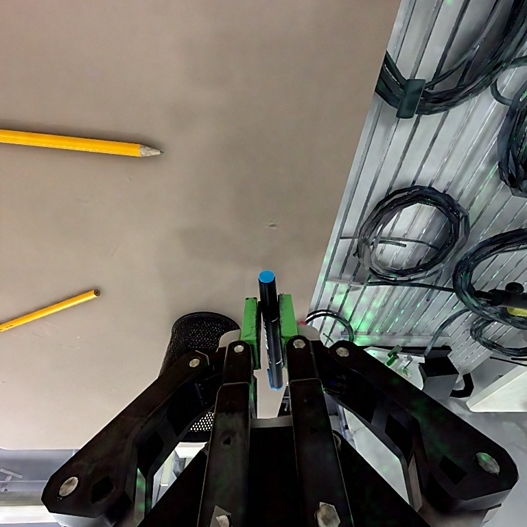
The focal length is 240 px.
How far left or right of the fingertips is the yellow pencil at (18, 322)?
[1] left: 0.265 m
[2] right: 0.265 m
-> 1
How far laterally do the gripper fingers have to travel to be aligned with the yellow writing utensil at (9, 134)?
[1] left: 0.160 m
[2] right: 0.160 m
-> 1
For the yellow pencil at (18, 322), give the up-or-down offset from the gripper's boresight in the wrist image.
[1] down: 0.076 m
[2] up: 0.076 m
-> 1
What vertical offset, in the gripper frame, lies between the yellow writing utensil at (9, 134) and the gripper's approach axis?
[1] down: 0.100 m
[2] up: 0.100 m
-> 2
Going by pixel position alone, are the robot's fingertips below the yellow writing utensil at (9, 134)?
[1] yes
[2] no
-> 1
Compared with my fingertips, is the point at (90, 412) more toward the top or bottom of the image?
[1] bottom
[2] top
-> 1
